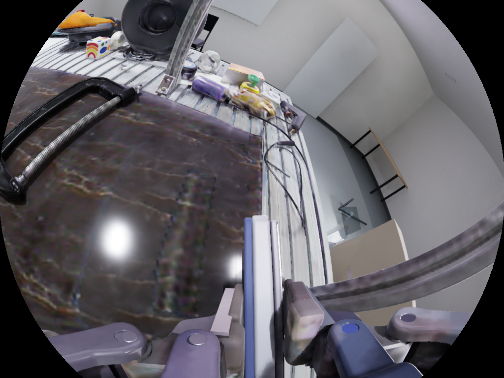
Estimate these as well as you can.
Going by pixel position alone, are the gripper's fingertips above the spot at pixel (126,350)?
Yes.
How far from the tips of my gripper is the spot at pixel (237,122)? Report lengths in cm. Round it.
It measures 38 cm.
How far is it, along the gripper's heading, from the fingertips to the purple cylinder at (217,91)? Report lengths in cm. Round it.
Around 25 cm forward.
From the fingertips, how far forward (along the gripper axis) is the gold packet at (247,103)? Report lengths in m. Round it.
Still 0.28 m.
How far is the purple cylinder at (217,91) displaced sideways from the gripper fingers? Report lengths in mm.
Around 88 mm left.
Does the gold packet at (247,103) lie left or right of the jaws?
Left, I think.
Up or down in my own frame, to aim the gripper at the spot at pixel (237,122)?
The gripper should go up.
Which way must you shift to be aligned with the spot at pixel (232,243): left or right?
Pretty sure it's left.
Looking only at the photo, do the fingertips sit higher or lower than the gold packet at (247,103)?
In the photo, the fingertips appear lower than the gold packet at (247,103).
